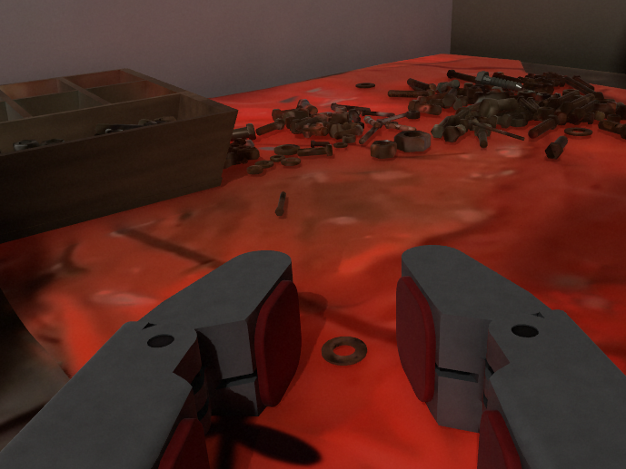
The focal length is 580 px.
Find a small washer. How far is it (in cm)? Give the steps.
Pixel: (342, 360)
Endpoints: (321, 351), (366, 351)
Span in pixels = 366 - 321 = 45 px
True span ≈ 1.5 cm
Distance = focal length * true span / span in pixels = 580 * 1.5 / 45 = 19.3 cm
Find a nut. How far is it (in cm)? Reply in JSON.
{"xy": [415, 141], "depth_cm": 38.4}
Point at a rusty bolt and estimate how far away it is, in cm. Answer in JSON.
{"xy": [484, 107], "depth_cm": 42.8}
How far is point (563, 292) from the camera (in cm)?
22.4
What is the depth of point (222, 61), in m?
0.587
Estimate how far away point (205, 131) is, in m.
0.314
